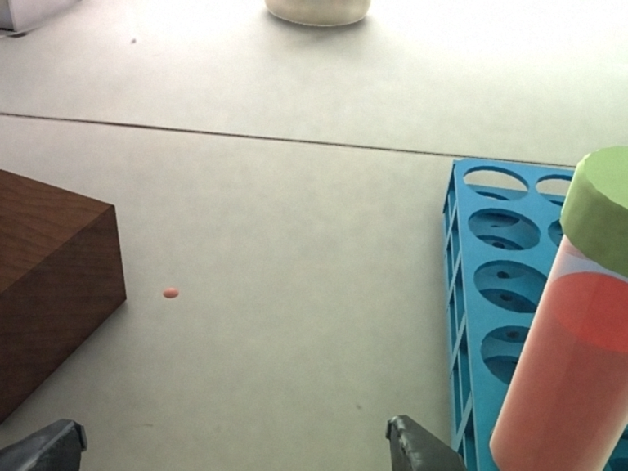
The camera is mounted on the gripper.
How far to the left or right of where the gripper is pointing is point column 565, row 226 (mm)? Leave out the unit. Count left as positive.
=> -64
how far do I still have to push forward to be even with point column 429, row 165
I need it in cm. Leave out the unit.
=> 26.3
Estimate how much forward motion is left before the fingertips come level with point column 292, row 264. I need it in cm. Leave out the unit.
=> 16.8
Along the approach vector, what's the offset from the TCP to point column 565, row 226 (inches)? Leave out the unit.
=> 1.3
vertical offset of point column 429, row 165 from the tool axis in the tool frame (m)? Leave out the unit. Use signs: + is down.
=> 0.046
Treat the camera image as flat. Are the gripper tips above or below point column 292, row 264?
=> below
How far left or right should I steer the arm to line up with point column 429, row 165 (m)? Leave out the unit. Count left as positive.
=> -0.077
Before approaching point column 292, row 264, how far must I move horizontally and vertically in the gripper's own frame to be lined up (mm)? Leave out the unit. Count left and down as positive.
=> (-3, 58)
